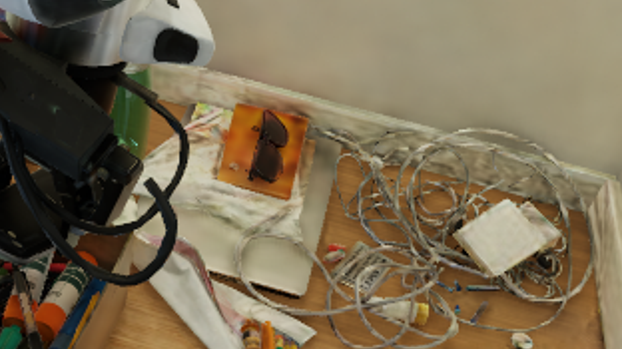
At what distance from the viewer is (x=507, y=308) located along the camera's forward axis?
3.118 feet

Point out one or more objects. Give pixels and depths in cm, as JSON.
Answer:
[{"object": "tangled cables", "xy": [403, 270], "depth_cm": 86.8}, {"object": "white cloth", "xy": [194, 296], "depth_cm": 81.4}, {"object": "white square box", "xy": [505, 234], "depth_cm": 98.0}]

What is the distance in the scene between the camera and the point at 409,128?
3.631 feet

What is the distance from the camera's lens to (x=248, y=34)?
42.57 inches

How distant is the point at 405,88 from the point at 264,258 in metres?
0.322

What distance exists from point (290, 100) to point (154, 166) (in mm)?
233

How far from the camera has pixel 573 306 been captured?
97.9cm

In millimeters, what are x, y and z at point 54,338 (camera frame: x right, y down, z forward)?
(-234, 148, 710)

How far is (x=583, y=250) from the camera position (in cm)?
107.0

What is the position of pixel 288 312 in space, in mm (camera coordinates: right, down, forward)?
(-25, 145, 849)

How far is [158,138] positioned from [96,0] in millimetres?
686

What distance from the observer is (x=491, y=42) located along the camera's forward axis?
1040 mm

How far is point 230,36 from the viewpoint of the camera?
3.565ft

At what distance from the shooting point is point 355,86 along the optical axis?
1100mm
